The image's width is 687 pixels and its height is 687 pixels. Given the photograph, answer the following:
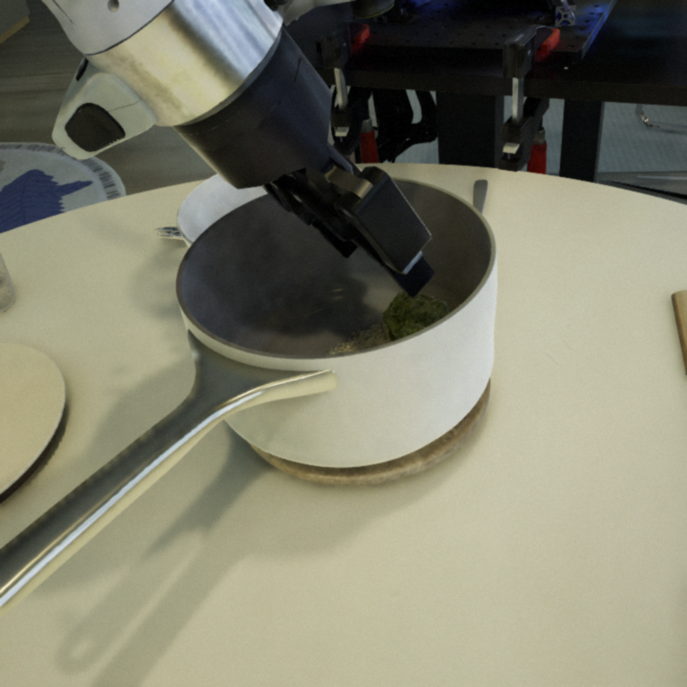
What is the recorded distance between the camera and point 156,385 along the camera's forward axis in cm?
57.0

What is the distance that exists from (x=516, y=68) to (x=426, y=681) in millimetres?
555

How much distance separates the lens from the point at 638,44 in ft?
2.49

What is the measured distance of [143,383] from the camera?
574mm

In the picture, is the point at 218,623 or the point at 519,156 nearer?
the point at 218,623

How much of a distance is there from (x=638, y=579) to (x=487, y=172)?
18.77 inches

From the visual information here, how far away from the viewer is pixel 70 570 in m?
0.45

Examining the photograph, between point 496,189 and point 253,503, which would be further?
point 496,189

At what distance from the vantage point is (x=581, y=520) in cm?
43.1

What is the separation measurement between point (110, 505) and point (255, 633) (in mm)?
130

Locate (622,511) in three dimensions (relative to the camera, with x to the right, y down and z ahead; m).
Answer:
(0.164, 0.099, 0.432)

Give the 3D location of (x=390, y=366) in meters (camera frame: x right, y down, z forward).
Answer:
(0.025, 0.012, 0.393)

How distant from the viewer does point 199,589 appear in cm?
42.7

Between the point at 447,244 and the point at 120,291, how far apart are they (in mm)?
320

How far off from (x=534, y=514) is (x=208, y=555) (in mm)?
197

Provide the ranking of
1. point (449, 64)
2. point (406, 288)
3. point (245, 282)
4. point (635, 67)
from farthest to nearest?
point (449, 64) > point (635, 67) > point (245, 282) > point (406, 288)

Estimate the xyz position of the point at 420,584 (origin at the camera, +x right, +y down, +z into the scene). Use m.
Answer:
(0.043, 0.135, 0.412)

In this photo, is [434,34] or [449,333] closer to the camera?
[449,333]

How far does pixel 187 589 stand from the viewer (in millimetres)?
428

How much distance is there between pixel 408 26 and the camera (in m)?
0.86

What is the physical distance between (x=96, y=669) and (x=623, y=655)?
10.87 inches

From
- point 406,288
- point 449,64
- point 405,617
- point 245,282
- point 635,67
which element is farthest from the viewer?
point 449,64

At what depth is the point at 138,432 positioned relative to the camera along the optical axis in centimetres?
53.3
